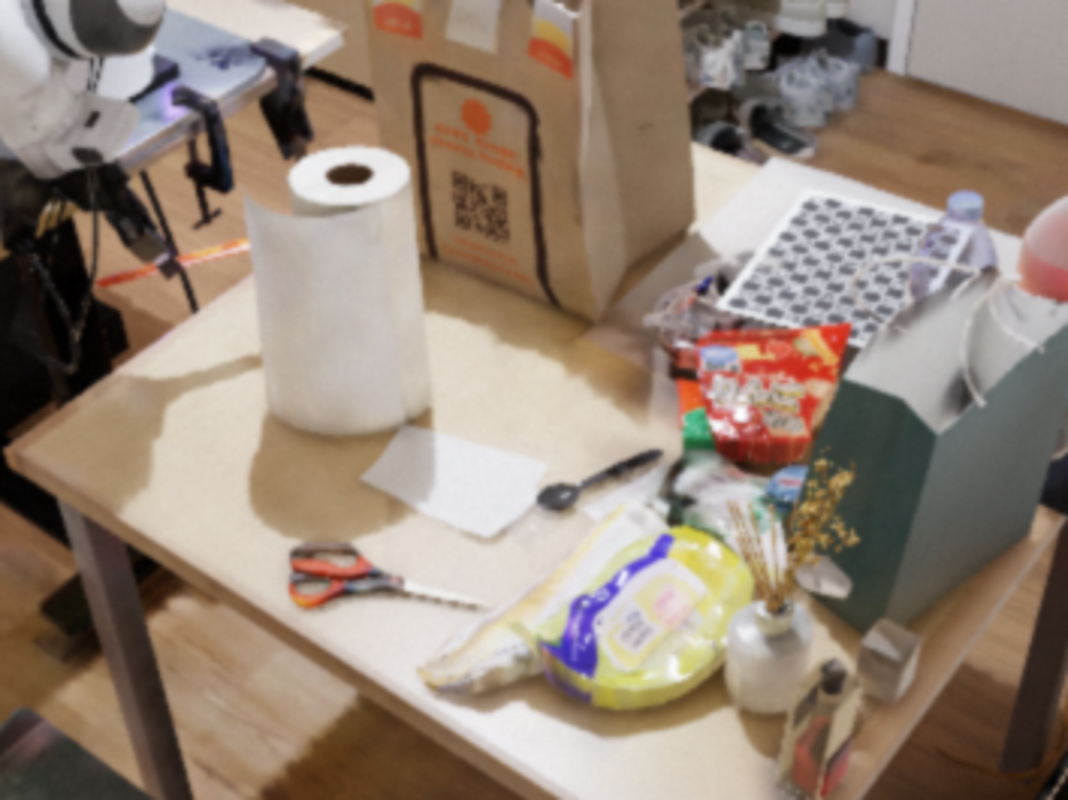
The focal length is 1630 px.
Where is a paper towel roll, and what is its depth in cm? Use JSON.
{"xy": [348, 224], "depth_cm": 152.2}
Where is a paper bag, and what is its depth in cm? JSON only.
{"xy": [514, 25], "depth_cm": 164.0}
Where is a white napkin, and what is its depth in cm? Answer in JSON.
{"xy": [451, 484], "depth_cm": 163.0}
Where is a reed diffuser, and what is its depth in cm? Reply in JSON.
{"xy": [752, 671], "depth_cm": 136.3}
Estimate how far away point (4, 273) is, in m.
2.937
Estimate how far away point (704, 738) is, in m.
1.384
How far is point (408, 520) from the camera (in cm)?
159.9
